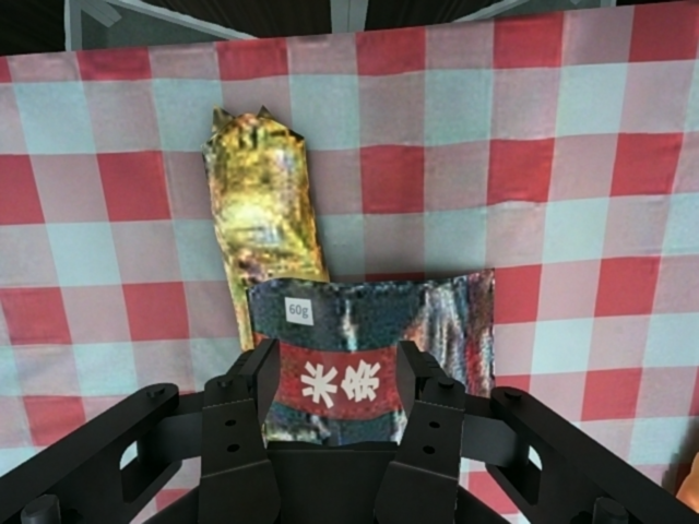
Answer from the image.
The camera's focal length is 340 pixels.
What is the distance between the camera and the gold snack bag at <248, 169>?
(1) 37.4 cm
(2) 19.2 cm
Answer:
2
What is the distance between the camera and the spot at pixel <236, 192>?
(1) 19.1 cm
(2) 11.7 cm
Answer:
1
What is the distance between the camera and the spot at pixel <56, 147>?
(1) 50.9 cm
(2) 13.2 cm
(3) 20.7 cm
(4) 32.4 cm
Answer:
3
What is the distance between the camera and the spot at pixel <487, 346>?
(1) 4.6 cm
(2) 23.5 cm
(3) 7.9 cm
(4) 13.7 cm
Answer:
2
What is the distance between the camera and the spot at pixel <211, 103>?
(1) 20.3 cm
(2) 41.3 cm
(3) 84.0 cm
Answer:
1
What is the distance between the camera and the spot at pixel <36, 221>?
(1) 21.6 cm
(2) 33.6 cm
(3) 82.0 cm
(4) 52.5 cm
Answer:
1
